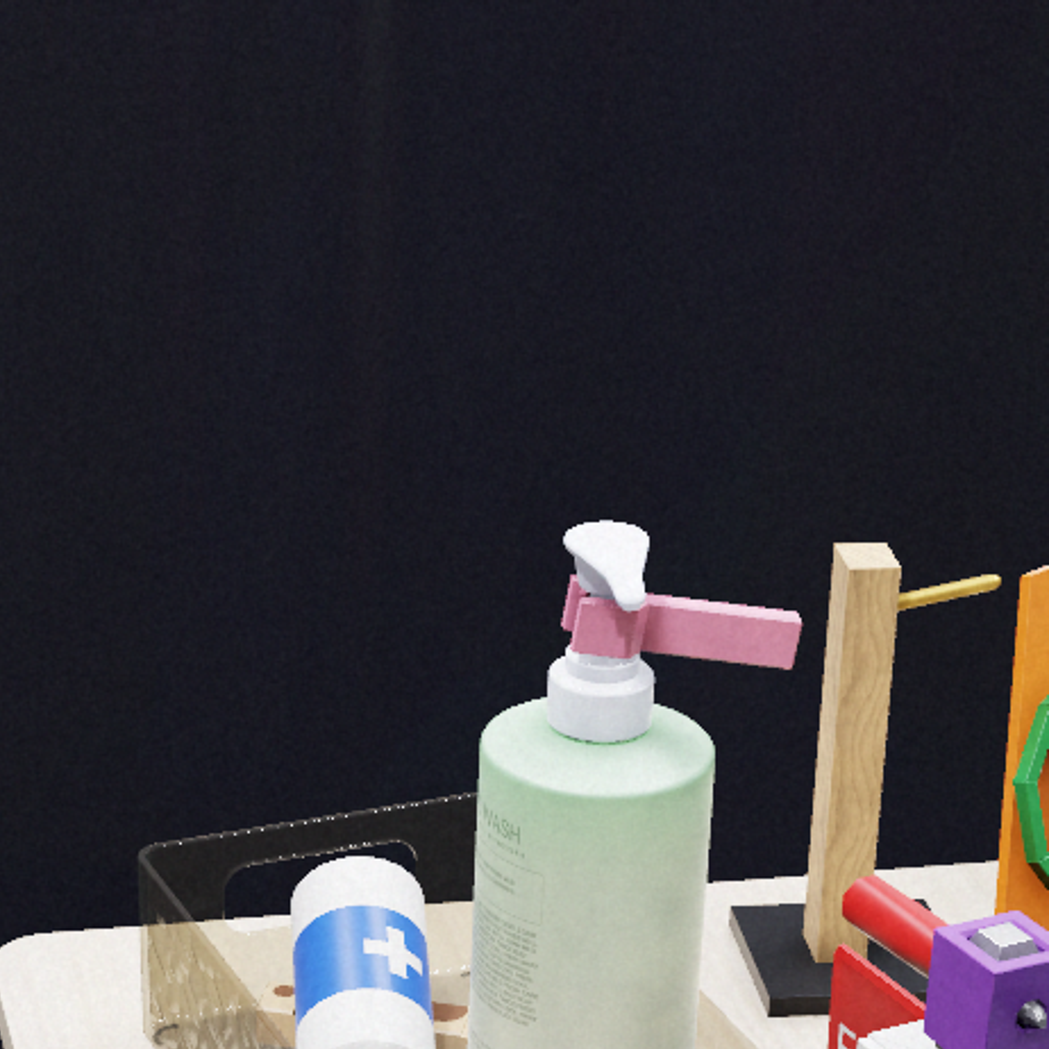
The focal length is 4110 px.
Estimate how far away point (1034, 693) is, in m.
1.210
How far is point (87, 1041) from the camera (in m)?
1.552
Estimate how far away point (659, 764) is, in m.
1.344
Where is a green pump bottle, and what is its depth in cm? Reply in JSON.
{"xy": [618, 866], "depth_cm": 134.1}
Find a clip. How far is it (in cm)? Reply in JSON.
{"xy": [698, 636], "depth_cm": 134.8}
